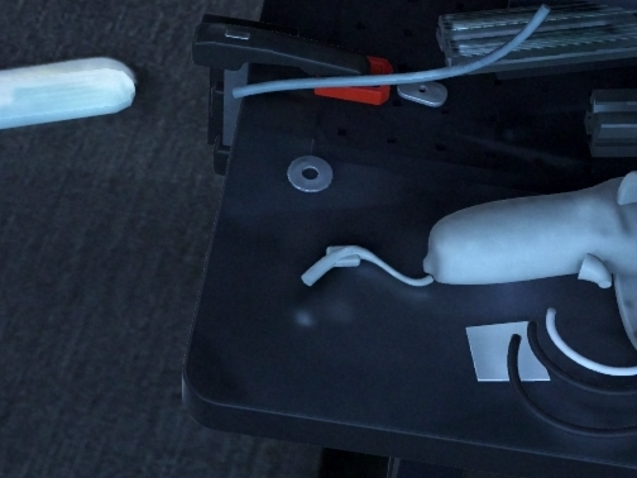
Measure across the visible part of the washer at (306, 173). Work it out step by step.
Real span ≈ 2.2 cm
Endpoints: (288, 173), (332, 173)
Span in the image = 332 - 288 = 44 px
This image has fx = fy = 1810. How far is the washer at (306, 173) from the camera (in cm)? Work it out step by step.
Depth = focal length * real span / span in the image = 1810 * 2.2 / 44 = 90.5 cm
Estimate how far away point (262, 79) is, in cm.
95.7
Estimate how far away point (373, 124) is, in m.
0.93
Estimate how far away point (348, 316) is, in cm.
86.6
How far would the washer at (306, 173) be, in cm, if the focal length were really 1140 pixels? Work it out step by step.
Depth = focal length * real span / span in the image = 1140 * 2.2 / 44 = 57.0 cm
